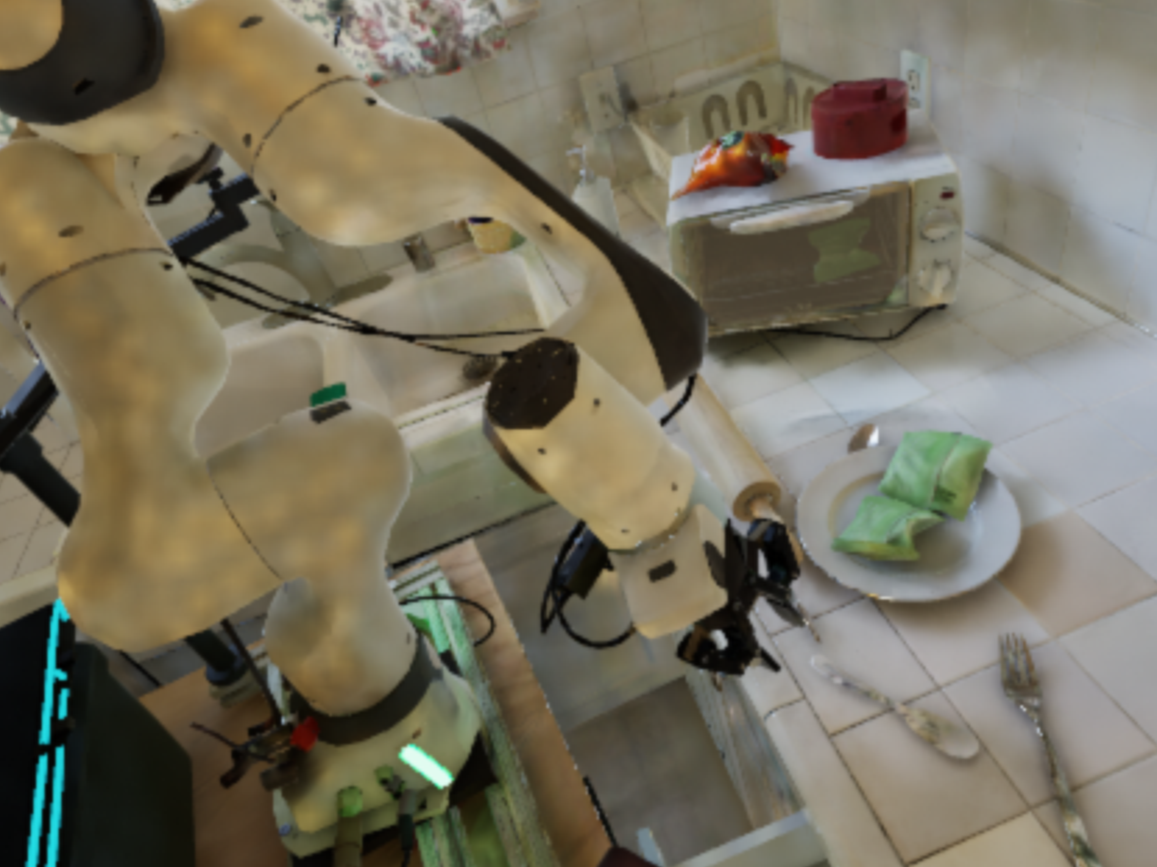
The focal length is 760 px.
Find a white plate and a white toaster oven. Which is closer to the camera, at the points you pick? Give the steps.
White plate: pixel (826, 500), depth ≈ 81.4 cm
White toaster oven: pixel (776, 246), depth ≈ 97.7 cm
Comparison: 81.4 < 97.7
Answer: white plate
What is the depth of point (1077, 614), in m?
0.673
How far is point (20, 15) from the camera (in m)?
0.436
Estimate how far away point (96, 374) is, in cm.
50.7
